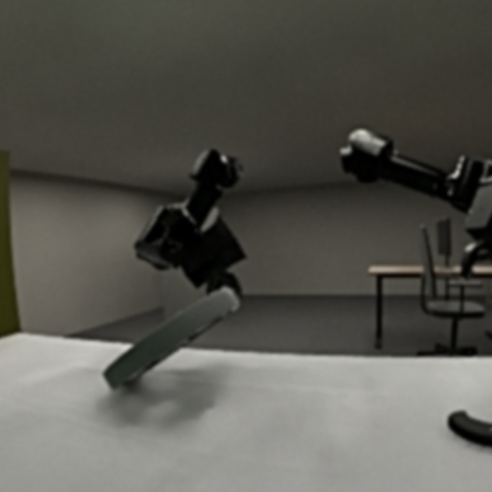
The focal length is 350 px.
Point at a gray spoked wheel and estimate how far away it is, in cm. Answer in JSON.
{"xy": [122, 369], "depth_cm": 53.5}
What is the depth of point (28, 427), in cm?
50.4
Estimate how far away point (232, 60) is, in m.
1.899
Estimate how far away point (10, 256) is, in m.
1.239
